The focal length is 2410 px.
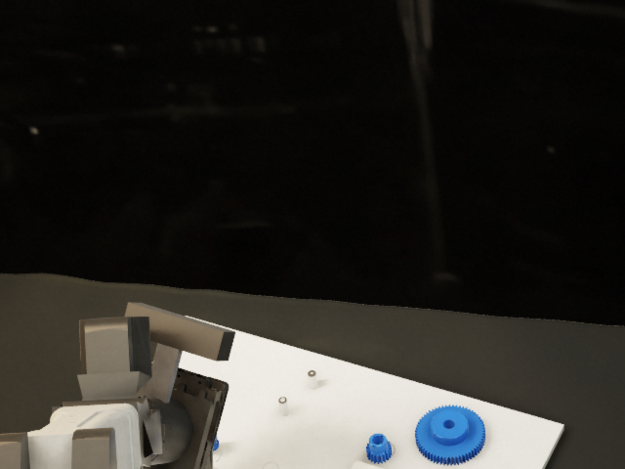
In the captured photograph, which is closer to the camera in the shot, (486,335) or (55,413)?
(55,413)

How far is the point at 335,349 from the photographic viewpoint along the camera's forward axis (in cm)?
224.1

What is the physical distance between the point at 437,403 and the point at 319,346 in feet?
0.447

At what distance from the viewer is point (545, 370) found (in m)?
2.195

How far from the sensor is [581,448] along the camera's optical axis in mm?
2129

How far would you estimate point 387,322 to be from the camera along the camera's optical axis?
2.252 metres

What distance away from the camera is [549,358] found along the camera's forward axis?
7.227 ft

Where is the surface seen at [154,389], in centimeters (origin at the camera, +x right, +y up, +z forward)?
(-13.0, -12.8, 198.7)

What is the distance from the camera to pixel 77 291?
91.29 inches

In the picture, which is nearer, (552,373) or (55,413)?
(55,413)

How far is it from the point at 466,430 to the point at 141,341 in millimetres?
346

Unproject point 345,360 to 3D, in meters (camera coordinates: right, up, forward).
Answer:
(0.030, -0.116, 2.231)

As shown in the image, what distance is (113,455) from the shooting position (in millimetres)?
1639

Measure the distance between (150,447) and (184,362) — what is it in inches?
15.38

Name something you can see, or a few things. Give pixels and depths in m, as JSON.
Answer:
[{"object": "small blue gear", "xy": [376, 447], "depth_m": 2.121}]

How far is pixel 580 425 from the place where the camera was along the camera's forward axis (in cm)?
214.7

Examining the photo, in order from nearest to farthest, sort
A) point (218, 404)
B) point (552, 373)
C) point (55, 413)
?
point (55, 413) < point (218, 404) < point (552, 373)

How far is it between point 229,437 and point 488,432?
234 mm
